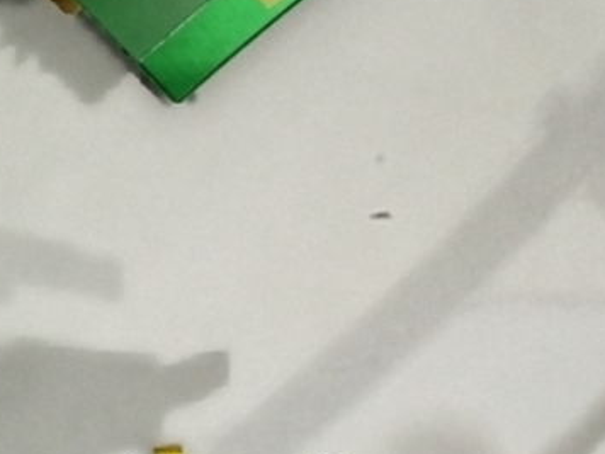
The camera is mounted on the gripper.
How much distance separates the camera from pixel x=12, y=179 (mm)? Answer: Approx. 188 mm.
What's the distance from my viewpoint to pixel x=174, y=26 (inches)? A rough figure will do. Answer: Approx. 4 in.
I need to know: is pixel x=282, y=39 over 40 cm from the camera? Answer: No.
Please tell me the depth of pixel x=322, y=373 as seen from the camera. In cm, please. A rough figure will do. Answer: Approx. 24 cm.
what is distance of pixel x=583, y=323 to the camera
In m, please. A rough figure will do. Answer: Approx. 0.27 m.
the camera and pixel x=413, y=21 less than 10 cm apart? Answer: No.
